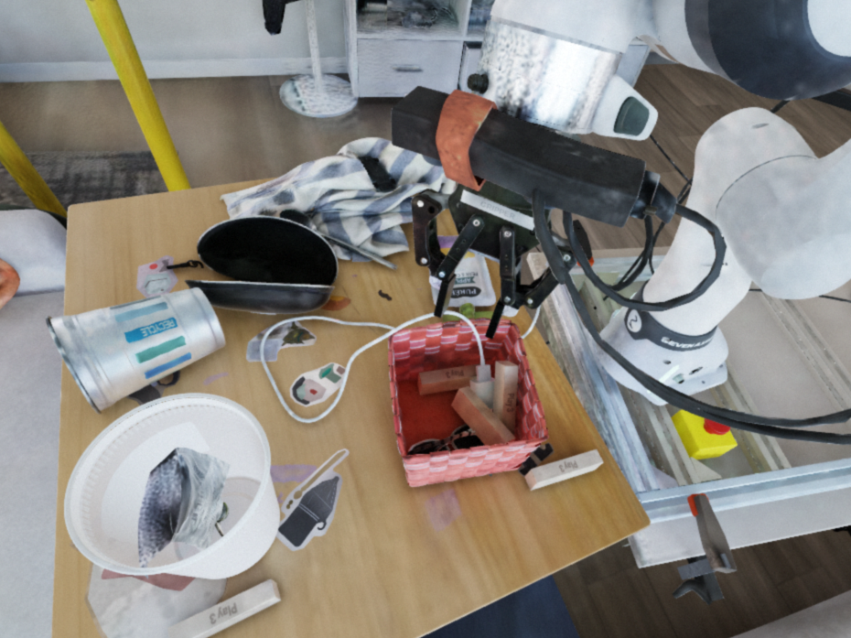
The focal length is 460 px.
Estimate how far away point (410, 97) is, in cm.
25.8
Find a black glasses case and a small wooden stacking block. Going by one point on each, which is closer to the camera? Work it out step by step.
Black glasses case: pixel (273, 249), depth ~ 57.9 cm
Small wooden stacking block: pixel (555, 472), depth ~ 45.0 cm
Compare the depths: 45.0 < 57.9
Answer: small wooden stacking block
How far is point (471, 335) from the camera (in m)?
0.477
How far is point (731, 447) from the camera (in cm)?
72.8
